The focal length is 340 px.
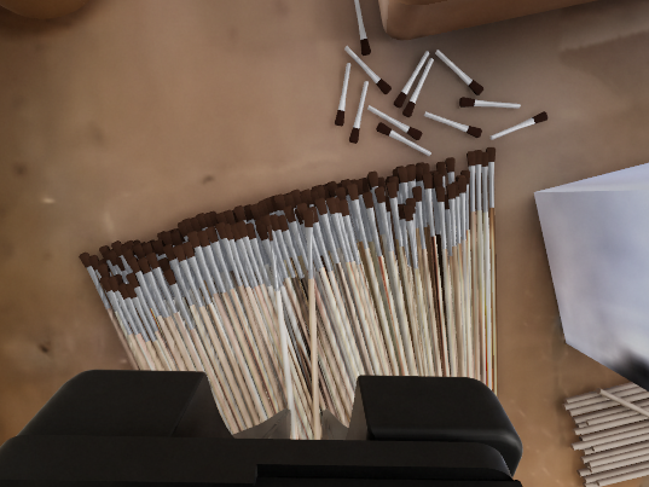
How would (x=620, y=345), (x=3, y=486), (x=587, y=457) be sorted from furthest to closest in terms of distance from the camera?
1. (x=587, y=457)
2. (x=620, y=345)
3. (x=3, y=486)

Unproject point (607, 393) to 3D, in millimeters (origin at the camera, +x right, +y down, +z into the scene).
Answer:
(196, 105, 230)

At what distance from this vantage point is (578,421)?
0.773 feet

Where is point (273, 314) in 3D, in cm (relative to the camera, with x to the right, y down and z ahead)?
(-3.2, 4.5, 21.0)

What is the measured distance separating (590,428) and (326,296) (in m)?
0.212

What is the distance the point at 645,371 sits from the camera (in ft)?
0.578

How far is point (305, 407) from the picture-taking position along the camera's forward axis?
0.213 metres

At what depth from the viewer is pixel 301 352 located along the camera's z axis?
21.3 centimetres

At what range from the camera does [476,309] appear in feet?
0.764

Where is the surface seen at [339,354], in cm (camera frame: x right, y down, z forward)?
(0.9, 7.1, 21.1)

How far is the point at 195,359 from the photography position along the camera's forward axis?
21.6 centimetres

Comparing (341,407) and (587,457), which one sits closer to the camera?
(341,407)

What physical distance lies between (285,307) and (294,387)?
5.1 centimetres

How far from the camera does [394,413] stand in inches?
1.70

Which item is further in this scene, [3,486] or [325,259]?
[325,259]

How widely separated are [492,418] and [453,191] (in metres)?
0.199

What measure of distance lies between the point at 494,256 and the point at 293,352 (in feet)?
0.496

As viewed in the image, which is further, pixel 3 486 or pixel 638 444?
pixel 638 444

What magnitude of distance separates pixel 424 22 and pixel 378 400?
0.231 meters

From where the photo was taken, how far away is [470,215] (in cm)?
23.3

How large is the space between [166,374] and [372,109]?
0.717 feet

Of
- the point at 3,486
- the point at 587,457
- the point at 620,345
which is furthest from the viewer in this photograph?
the point at 587,457

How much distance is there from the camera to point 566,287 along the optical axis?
22.4cm
